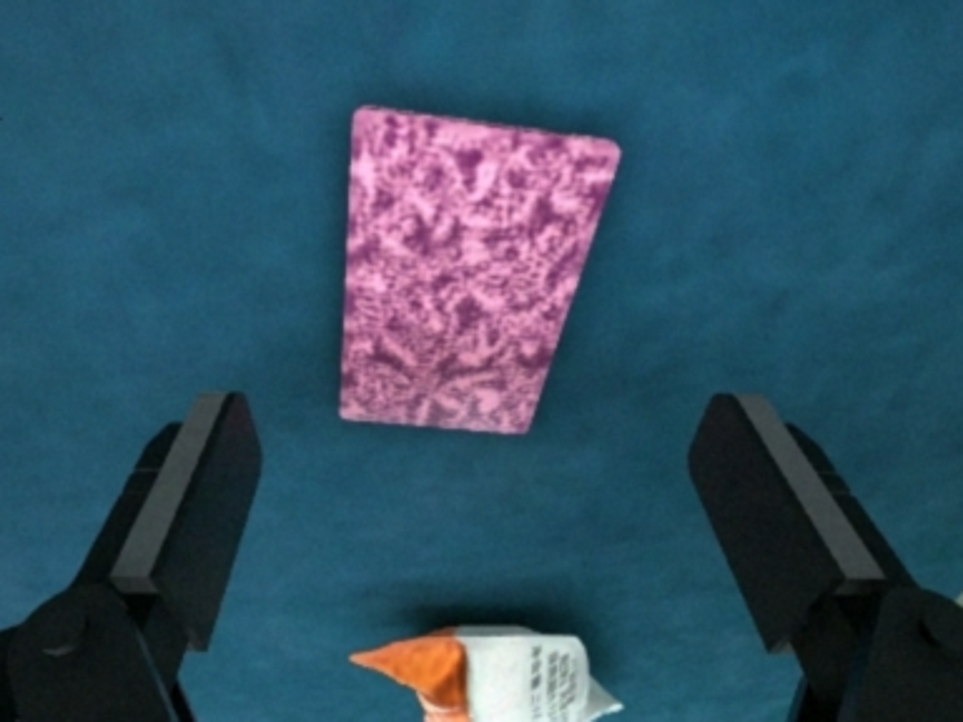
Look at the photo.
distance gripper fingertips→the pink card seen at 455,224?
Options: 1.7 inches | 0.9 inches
1.7 inches

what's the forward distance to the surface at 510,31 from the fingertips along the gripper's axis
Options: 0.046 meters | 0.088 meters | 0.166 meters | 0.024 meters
0.046 meters

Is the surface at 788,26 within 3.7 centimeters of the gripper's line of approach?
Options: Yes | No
No

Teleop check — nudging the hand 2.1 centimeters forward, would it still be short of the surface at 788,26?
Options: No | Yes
Yes

